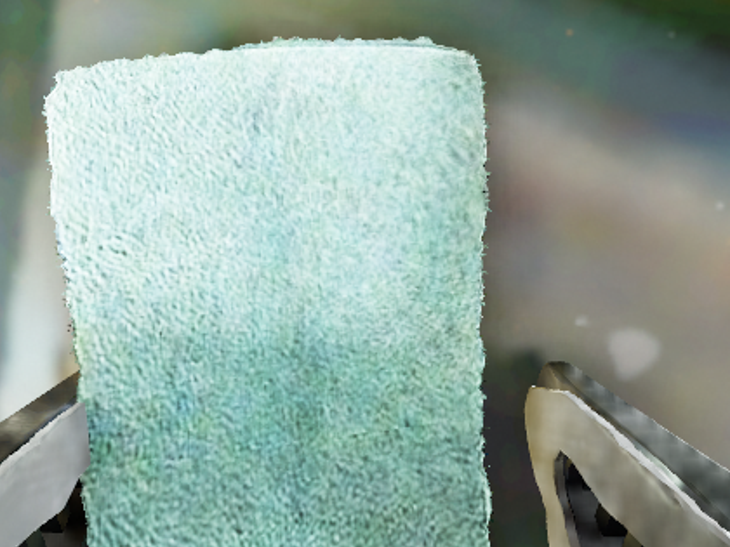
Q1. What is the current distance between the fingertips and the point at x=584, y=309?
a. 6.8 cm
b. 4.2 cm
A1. b

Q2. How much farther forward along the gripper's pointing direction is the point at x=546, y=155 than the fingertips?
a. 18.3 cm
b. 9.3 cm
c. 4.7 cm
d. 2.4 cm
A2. d

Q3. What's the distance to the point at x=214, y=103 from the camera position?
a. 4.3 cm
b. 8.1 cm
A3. b

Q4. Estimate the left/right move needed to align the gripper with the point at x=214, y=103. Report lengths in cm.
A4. left 1.5 cm

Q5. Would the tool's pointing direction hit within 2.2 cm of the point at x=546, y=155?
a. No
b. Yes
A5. a

